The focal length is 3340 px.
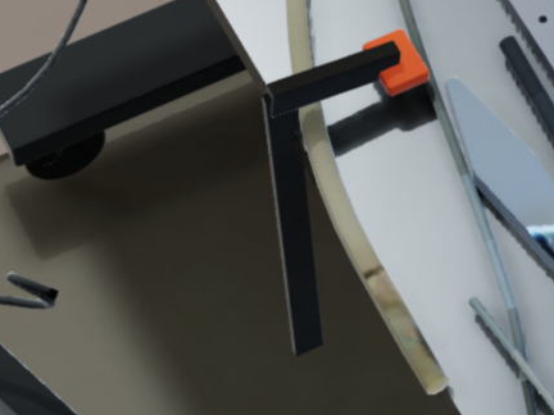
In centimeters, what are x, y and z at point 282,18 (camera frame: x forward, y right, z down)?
(191.7, 0.3, -10.8)

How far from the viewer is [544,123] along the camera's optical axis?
1854mm

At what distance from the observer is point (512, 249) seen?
1.824 m

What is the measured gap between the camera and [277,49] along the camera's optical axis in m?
1.906

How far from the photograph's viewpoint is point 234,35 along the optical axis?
192.0cm

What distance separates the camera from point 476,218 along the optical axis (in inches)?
71.90

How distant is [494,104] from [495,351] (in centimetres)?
16.1

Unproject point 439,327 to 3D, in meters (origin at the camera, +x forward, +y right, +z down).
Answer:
(1.800, 0.087, 0.064)

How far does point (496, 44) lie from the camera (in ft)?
6.230

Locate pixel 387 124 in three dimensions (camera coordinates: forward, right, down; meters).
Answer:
(1.873, 0.062, -0.046)

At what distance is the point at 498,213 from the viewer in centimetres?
183.7

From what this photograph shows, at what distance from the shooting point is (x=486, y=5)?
75.36 inches

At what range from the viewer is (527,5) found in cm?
188.9

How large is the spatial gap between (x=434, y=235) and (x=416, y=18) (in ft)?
0.482
